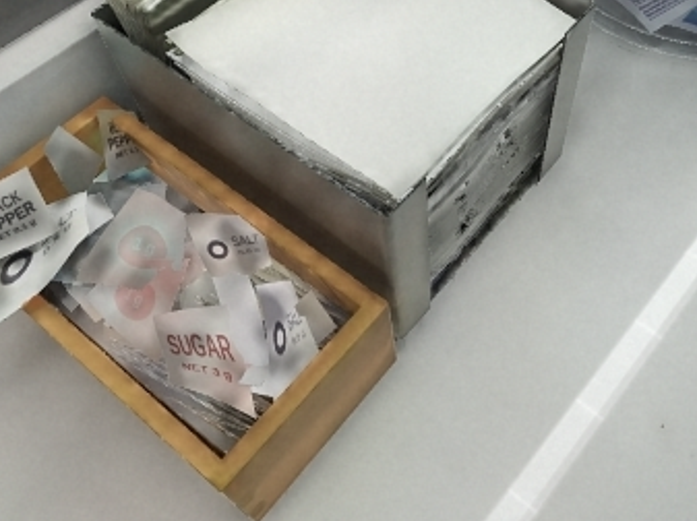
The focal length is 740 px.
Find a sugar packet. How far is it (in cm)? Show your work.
Location: (218, 369)
Opposite edges: (168, 377), (241, 357)
Size in the image = sqrt((241 - 168)^2 + (377 - 357)^2) = 76 px
True size ≈ 2.8 cm
Depth = focal length * true size / size in the image = 740 * 2.8 / 76 = 27.3 cm
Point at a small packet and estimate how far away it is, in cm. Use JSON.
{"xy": [123, 304], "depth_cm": 29.7}
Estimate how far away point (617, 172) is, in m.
0.403
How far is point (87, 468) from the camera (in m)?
0.316
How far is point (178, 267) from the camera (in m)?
0.304
